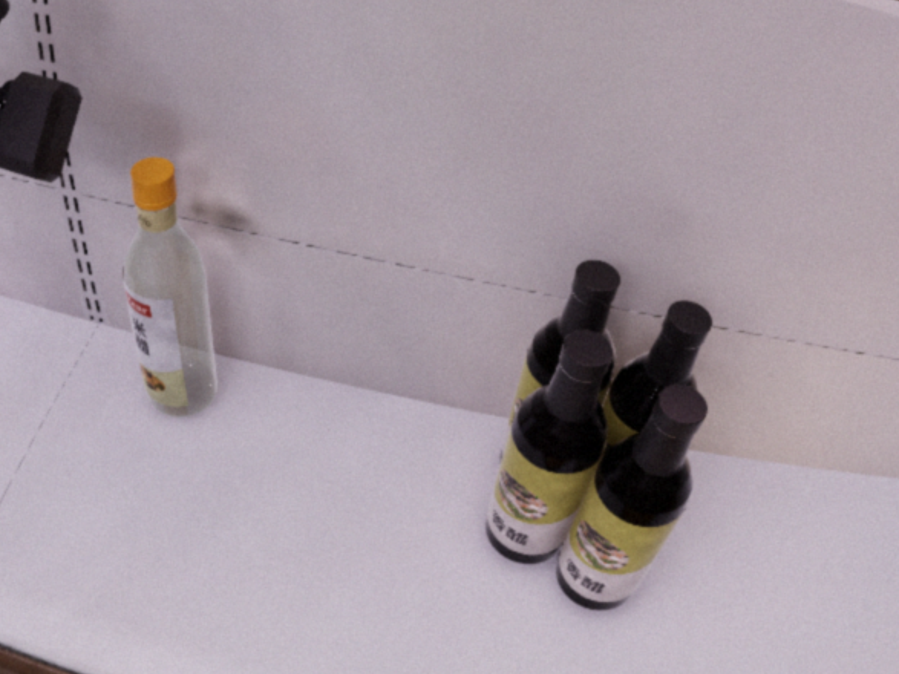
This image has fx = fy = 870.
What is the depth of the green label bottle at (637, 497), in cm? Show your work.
Real span ≈ 6.9 cm
Edge pixels: (594, 471), (678, 522)
Span in pixels = √((678 − 594)² + (522 − 471)²) = 98 px
Depth = focal length × real span / span in pixels = 870 × 6.9 / 98 = 61.3 cm
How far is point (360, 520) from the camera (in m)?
0.691
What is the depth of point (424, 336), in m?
0.745
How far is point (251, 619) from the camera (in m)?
0.600
